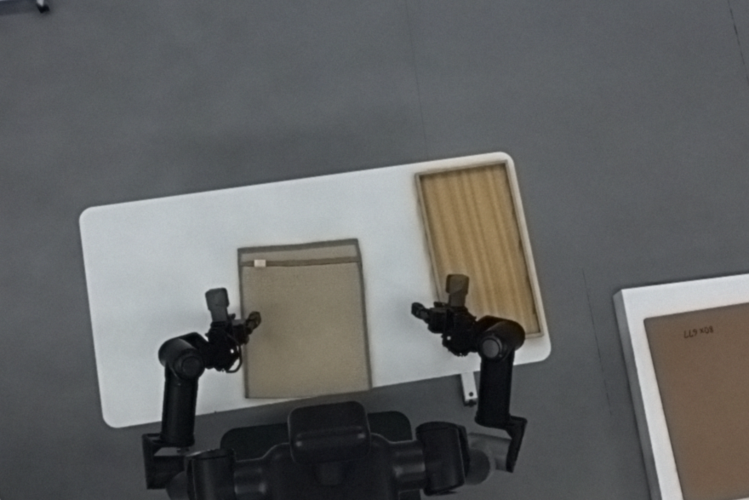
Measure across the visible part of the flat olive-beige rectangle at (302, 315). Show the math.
True size ≈ 41.7 cm
Edges: (297, 243), (309, 396)
Size in pixels = √((309 - 297)² + (396 - 243)²) = 153 px
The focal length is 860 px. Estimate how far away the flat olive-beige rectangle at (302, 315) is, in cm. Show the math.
Depth = focal length × true size / size in pixels = 860 × 41.7 / 153 = 234.4 cm
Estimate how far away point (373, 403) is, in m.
3.056
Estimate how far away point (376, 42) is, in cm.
329.8
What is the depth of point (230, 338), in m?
2.053
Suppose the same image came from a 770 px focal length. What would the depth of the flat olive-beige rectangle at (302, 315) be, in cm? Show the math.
Depth = focal length × true size / size in pixels = 770 × 41.7 / 153 = 209.9 cm
